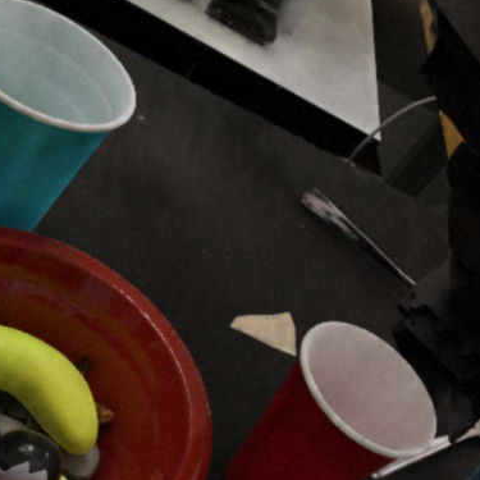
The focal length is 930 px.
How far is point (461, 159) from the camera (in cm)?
42.8
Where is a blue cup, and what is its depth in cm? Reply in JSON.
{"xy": [14, 152], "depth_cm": 43.1}
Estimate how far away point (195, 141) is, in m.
0.705
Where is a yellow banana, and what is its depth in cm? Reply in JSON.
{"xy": [45, 396], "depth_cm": 41.7}
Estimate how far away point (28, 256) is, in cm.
45.5
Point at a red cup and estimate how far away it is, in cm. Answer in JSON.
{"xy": [320, 446], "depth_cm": 42.5}
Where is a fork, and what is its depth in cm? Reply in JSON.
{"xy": [318, 200], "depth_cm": 71.6}
